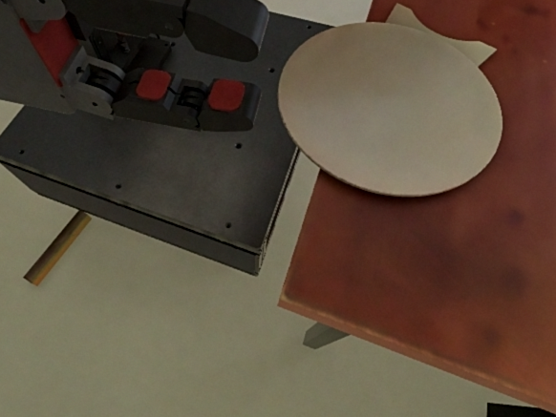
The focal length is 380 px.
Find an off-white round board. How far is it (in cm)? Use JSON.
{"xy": [397, 130], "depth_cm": 29.2}
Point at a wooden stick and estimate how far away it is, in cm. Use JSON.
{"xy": [78, 220], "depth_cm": 101.7}
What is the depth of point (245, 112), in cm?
34.0
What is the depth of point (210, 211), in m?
0.614
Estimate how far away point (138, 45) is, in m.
0.727
